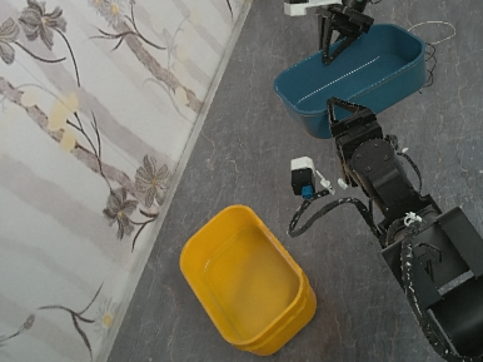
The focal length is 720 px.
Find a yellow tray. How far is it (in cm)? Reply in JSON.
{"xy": [239, 284], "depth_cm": 125.8}
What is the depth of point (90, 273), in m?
1.364
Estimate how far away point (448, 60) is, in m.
1.388
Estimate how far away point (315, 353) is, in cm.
114.9
